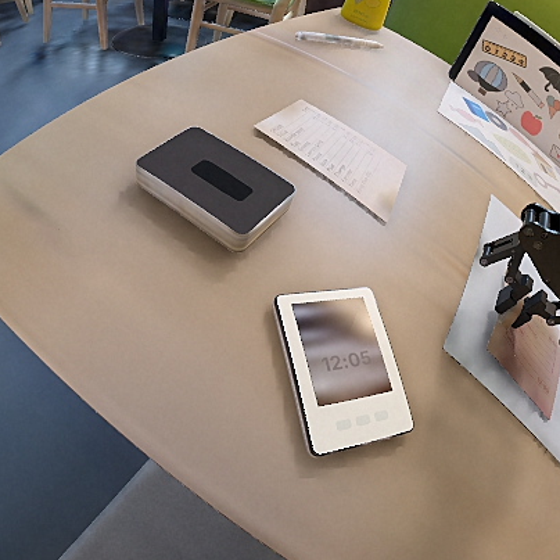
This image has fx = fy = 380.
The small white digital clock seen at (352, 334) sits 20.6 cm from the camera.
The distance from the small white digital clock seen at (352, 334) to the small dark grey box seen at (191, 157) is 14.5 cm.
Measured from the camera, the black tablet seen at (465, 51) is 48.0 cm away.
